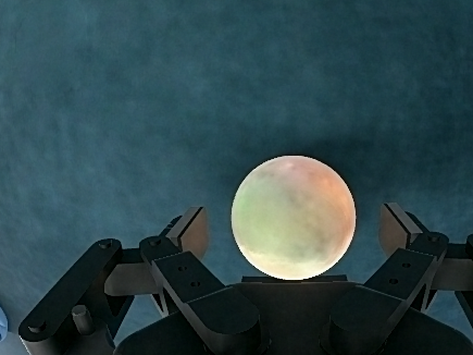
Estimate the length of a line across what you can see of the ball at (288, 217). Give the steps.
True size ~ 5.8 cm
Edges: (231, 217), (355, 217)
Size in pixels = 355 - 231 = 124 px
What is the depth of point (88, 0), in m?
0.171
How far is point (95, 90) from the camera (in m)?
0.180
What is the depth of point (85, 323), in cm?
5.8
